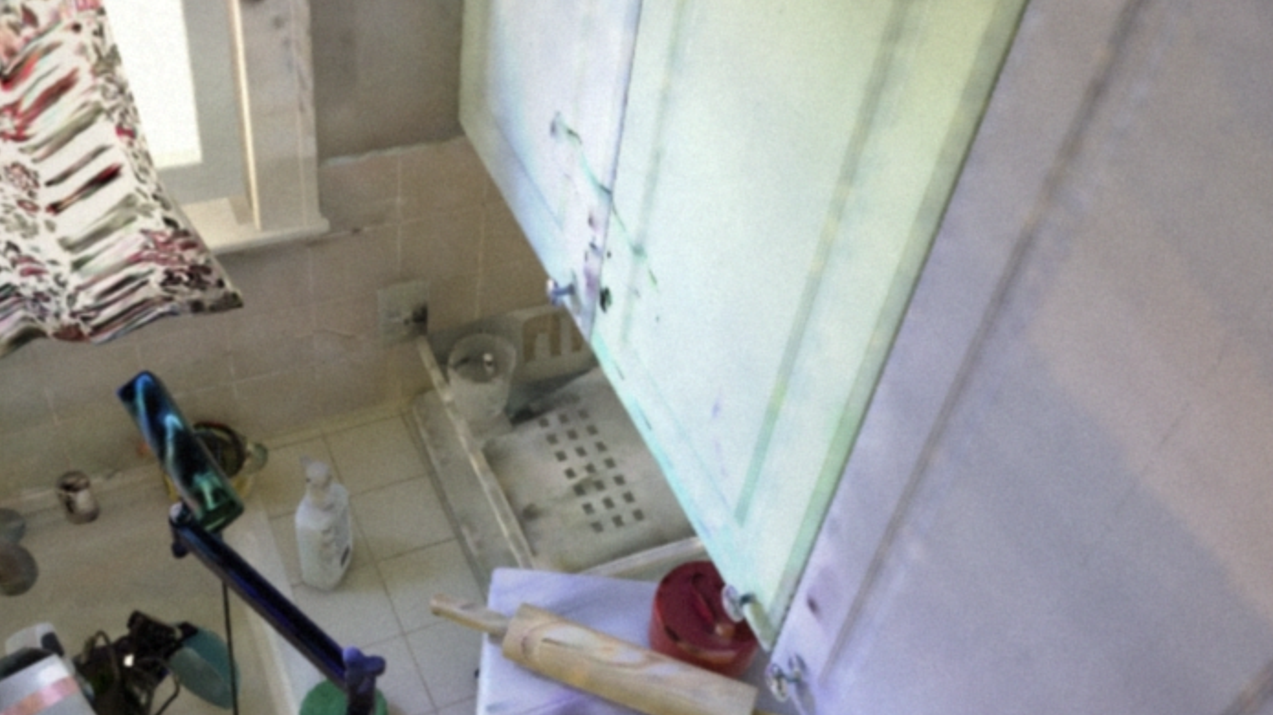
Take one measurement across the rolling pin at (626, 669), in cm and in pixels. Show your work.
Real size ≈ 6.1 cm
Edges: (615, 701), (636, 645)
Size in pixels = sqrt((636 - 615)^2 + (701 - 645)^2) = 60 px
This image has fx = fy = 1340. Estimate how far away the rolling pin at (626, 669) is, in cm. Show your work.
Depth = focal length * real size / size in pixels = 1340 * 6.1 / 60 = 136.2 cm
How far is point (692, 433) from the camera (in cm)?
115.2
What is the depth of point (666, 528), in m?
1.772
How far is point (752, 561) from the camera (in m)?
1.100
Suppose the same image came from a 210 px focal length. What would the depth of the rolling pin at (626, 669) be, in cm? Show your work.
Depth = focal length * real size / size in pixels = 210 * 6.1 / 60 = 21.4 cm
